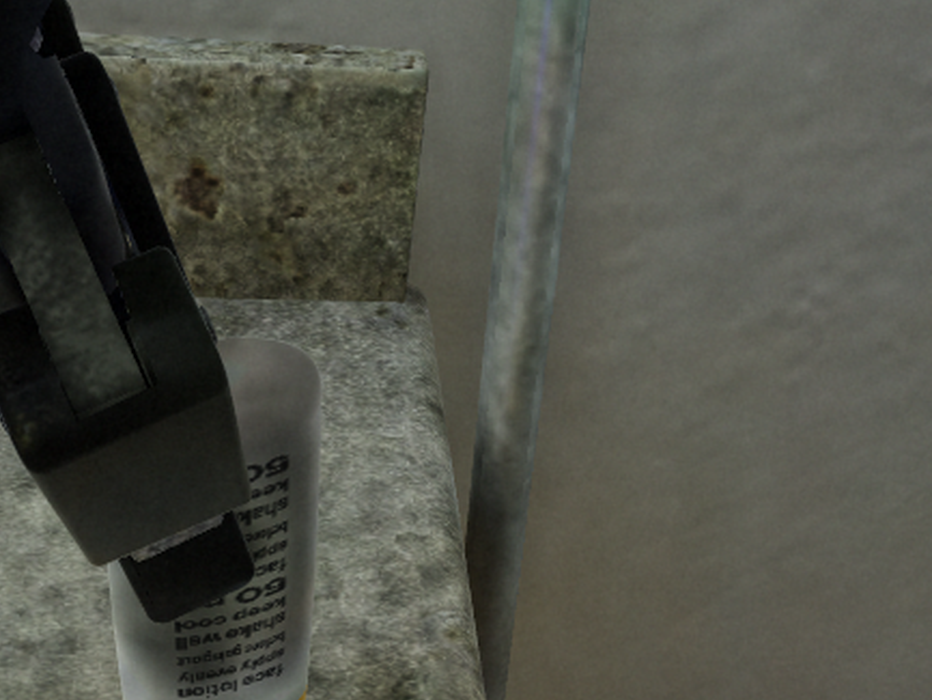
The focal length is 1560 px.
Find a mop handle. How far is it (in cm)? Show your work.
Pixel: (524, 207)
Edge pixels: (484, 345), (546, 353)
Apparent size = sqrt((546 - 484)**2 + (353 - 345)**2) = 63 px
True size ~ 1.7 cm
Depth = focal length * true size / apparent size = 1560 * 1.7 / 63 = 42.1 cm
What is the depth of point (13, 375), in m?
0.189
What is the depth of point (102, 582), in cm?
39.7
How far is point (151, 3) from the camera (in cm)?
42.6
